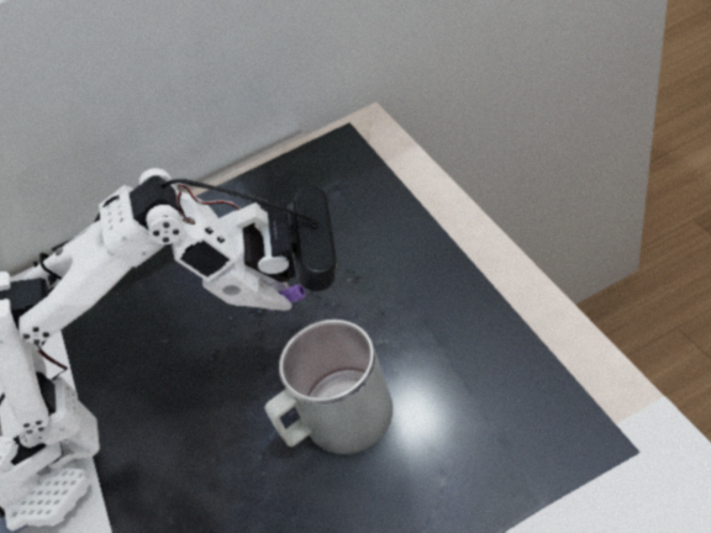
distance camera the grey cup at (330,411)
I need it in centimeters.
~64.7 centimeters
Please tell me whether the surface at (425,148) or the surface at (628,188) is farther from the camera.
the surface at (628,188)
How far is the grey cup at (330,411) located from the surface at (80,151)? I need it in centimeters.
~49.7 centimeters
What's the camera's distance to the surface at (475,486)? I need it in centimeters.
~66.0 centimeters
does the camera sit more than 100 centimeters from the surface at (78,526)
no
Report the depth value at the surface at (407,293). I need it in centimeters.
~82.2 centimeters
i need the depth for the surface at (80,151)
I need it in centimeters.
~91.5 centimeters
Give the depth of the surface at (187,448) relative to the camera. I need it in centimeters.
~74.8 centimeters
